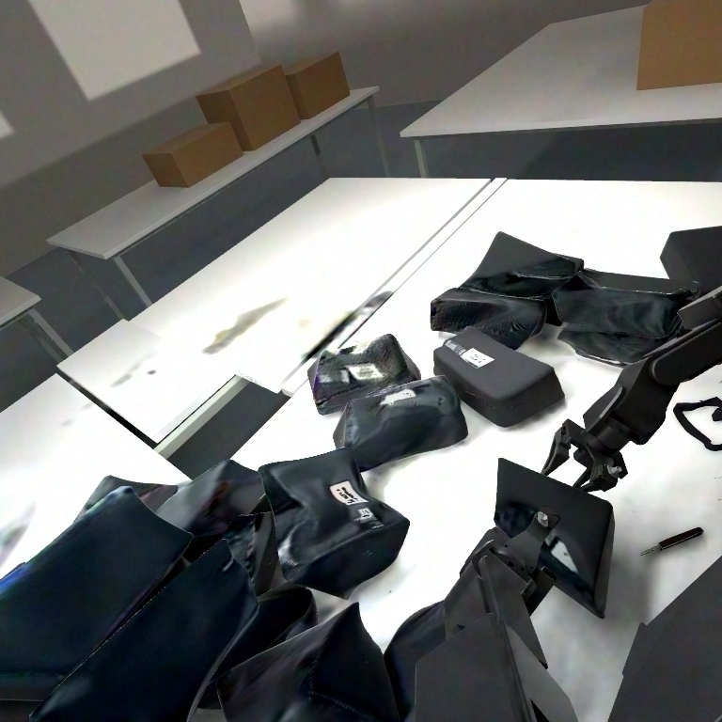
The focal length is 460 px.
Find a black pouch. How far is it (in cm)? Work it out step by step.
Location: (396, 415)
Endpoints: (333, 442), (460, 405)
Size in the image = sqrt((460 - 333)**2 + (442 - 405)**2) = 132 px
Physical size ~ 29.8 cm
Depth = focal length * physical size / size in the image = 460 * 29.8 / 132 = 103.8 cm
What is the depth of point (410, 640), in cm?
69.1
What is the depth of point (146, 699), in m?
0.639
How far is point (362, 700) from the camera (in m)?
0.582
